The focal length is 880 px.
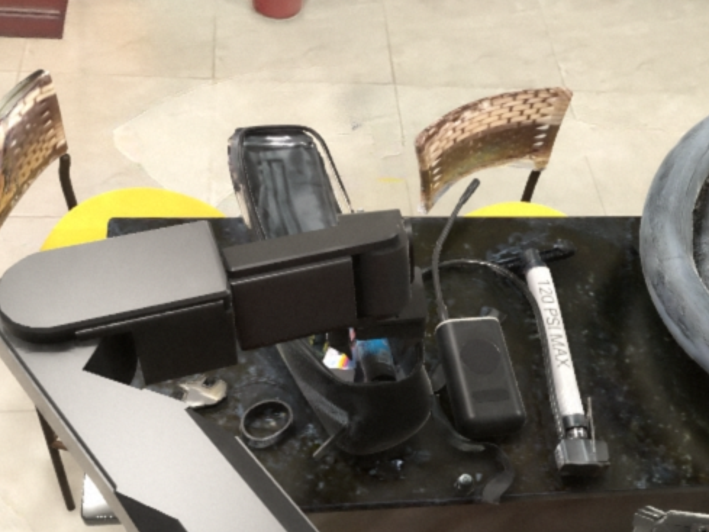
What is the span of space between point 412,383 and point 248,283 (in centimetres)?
27.4

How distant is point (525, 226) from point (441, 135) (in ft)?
1.11

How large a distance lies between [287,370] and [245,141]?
0.28 meters

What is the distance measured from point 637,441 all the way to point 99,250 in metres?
0.65

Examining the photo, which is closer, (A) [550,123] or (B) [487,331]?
(B) [487,331]

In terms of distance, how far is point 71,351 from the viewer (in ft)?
2.12

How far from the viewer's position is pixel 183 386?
0.98m

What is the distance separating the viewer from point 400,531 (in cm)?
126.0

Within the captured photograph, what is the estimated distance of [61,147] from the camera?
1.55 meters

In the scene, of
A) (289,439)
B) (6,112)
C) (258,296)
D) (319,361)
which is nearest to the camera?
(258,296)

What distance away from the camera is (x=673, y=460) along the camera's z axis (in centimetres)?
99.6

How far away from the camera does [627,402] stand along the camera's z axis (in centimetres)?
103.9

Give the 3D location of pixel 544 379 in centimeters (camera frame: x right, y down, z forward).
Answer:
(22.7, 13.5, 104.7)

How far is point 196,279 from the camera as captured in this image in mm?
669

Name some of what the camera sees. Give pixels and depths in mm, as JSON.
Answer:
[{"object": "black tool bag", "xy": [370, 410], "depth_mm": 897}, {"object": "white hand pump", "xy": [576, 450], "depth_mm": 949}, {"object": "bar stool", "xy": [484, 138], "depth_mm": 1562}, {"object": "black electric pump", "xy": [489, 393], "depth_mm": 976}]

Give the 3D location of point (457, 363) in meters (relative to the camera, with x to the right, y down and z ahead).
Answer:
(0.117, 0.110, 0.999)

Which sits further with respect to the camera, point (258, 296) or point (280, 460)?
point (280, 460)

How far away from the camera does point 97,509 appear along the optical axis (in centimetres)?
89.9
